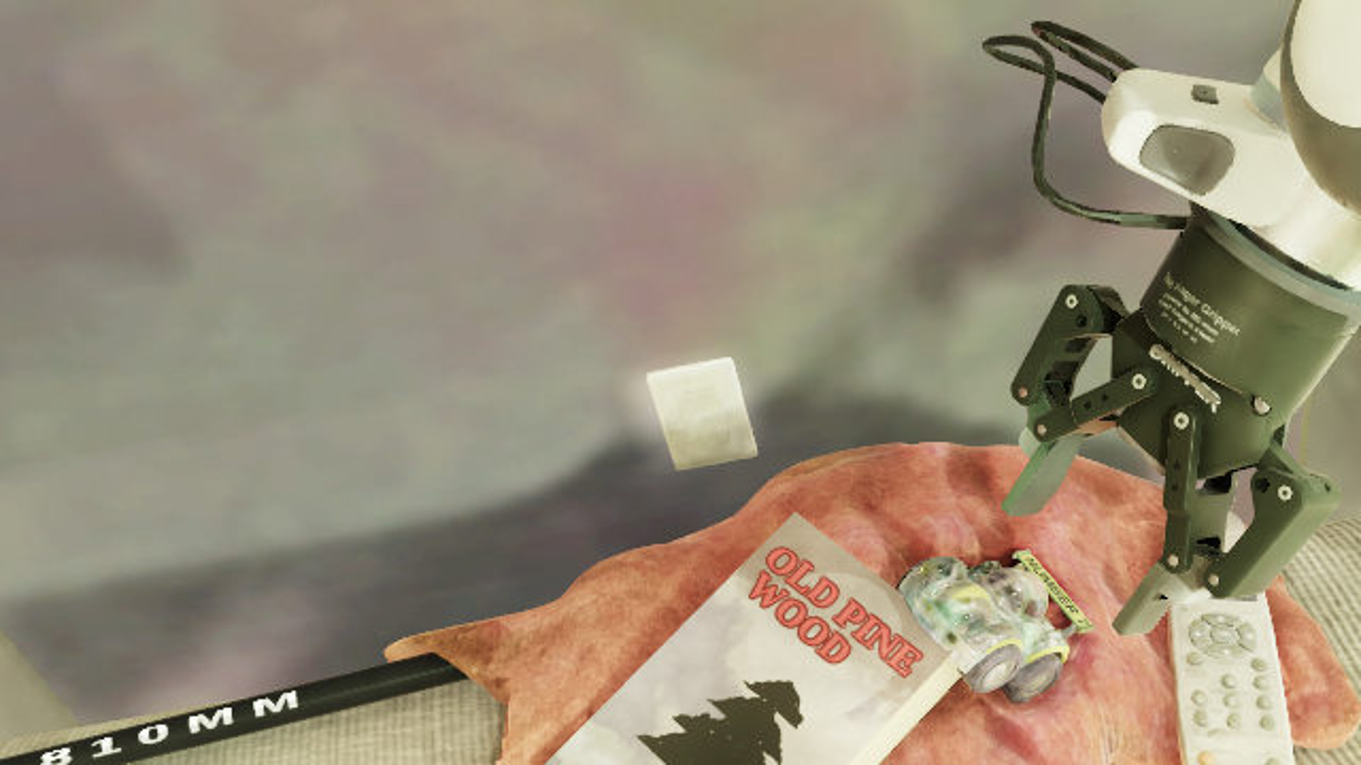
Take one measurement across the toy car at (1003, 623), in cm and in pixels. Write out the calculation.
True span ≈ 7.8 cm
Edge pixels: (946, 557), (1054, 682)
Span in the image = √((1054 - 946)² + (682 - 557)²) = 165 px
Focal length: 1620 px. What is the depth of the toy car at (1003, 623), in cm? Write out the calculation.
Depth = focal length · true span / span in the image = 1620 · 7.8 / 165 = 76.6 cm
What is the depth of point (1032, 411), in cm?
71.0
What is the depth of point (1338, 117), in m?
0.456
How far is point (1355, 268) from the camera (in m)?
0.579
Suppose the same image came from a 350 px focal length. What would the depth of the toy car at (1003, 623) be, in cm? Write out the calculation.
Depth = focal length · true span / span in the image = 350 · 7.8 / 165 = 16.5 cm
